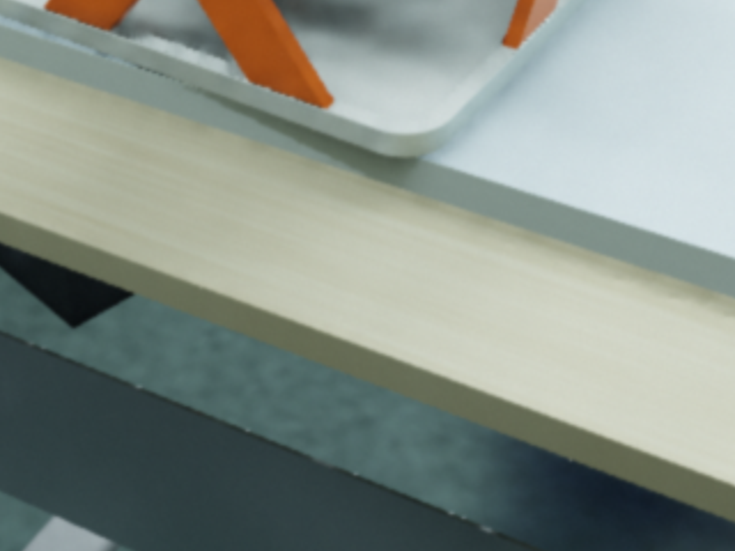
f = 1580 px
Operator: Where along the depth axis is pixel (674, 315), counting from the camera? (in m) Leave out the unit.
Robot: 0.601
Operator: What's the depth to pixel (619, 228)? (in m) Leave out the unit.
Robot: 0.615
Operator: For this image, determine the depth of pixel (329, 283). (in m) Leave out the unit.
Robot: 0.612
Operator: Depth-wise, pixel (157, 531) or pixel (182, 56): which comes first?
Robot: pixel (182, 56)
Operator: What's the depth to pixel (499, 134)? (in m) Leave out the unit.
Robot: 0.656
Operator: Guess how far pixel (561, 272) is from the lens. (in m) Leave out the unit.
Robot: 0.620
